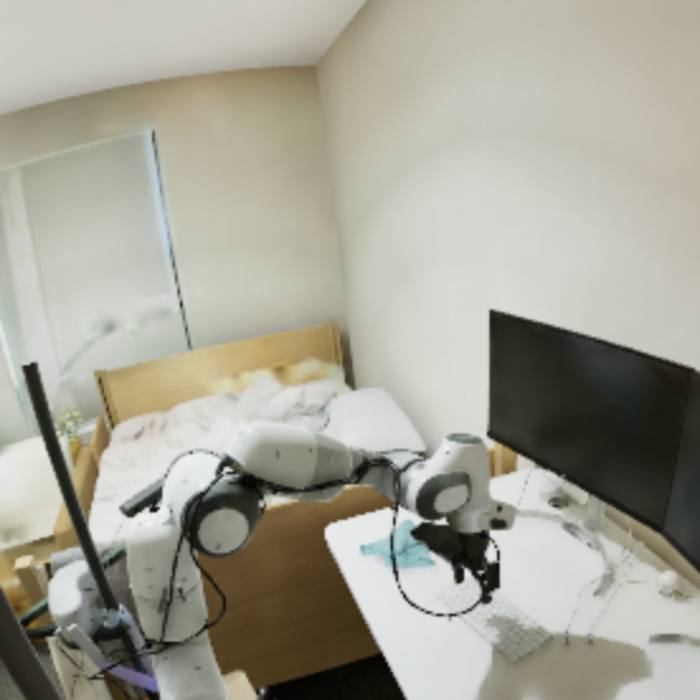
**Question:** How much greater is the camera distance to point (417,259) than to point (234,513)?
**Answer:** About 1776mm.

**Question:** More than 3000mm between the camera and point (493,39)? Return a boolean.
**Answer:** False

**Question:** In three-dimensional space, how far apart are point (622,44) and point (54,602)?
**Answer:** About 1722mm.

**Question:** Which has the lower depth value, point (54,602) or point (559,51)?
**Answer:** Point (54,602).

